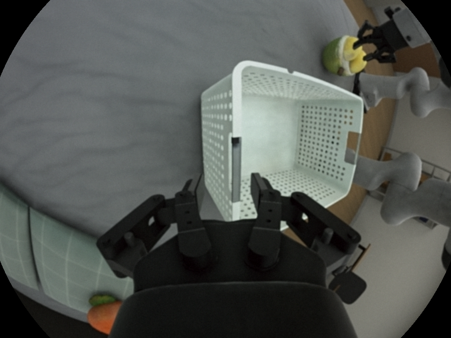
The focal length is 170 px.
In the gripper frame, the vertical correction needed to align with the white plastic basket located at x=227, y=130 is 41 millimetres up.
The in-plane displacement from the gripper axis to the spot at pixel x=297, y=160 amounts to 232 millimetres to the right and 83 millimetres down.
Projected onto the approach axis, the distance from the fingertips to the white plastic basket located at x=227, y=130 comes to 76 millimetres.
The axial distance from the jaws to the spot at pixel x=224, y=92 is 85 millimetres.
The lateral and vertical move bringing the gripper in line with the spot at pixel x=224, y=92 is 3 millimetres to the left and 90 millimetres up.
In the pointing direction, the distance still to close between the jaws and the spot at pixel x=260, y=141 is 303 millimetres.
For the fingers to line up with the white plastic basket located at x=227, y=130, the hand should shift 1 millimetre to the right.
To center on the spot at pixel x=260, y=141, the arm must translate right.
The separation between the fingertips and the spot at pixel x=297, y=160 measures 422 millimetres.
